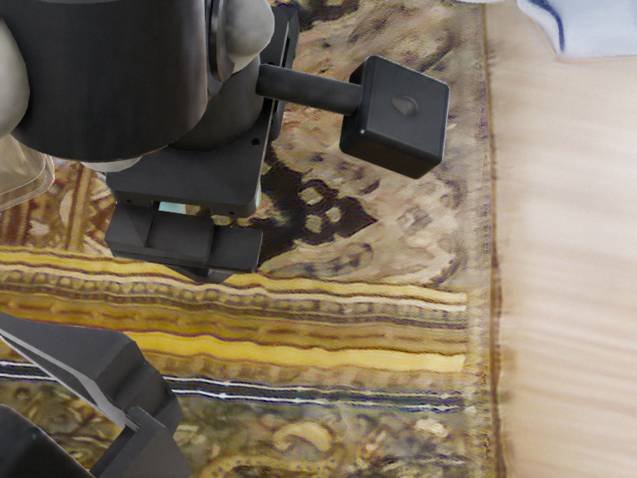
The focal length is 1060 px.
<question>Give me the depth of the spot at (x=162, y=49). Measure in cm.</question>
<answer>29.2 cm.</answer>
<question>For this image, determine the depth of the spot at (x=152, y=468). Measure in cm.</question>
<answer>I'd estimate 37.2 cm.</answer>
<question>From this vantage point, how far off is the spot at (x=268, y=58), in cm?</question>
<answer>Estimated at 47.9 cm.</answer>
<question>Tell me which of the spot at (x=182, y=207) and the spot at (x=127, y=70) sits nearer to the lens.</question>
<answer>Looks like the spot at (x=127, y=70).</answer>
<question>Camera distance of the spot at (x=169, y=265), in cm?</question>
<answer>Estimated at 50.5 cm.</answer>
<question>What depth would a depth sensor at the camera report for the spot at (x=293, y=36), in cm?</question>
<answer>The spot at (x=293, y=36) sits about 51.2 cm away.</answer>
